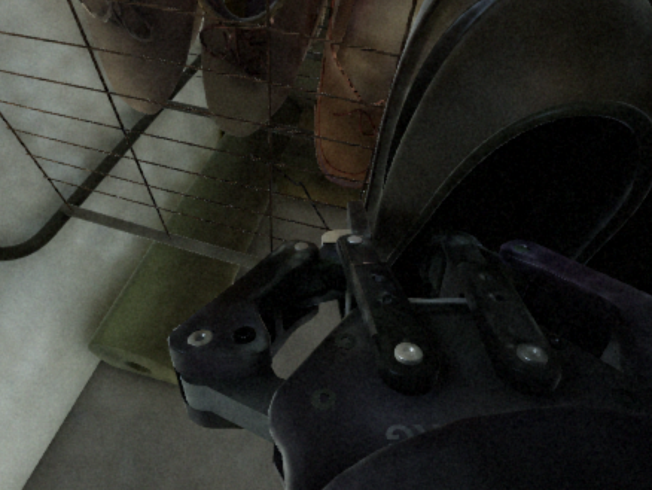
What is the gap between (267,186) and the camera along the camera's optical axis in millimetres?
668

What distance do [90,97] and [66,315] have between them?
25.9 centimetres

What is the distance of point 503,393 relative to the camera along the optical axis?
0.243 feet

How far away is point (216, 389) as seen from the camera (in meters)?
0.082

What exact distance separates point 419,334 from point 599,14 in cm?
7.7

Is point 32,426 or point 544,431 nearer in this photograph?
point 544,431

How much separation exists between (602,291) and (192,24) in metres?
0.375

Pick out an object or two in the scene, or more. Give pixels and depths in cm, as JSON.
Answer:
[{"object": "shoe rack", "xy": [63, 213], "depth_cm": 36.0}]

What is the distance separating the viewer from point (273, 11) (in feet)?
0.830

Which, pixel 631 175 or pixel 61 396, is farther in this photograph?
pixel 61 396

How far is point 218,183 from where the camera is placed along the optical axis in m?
0.596

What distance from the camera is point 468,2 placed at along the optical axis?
9.8cm

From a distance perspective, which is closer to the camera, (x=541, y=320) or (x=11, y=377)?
(x=541, y=320)

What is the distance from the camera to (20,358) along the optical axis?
377 mm

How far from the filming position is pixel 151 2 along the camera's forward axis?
290 mm

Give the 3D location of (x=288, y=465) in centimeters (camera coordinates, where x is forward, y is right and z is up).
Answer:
(6.4, -0.7, -3.9)

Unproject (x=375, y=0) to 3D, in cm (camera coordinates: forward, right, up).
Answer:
(30.5, 4.2, 21.0)
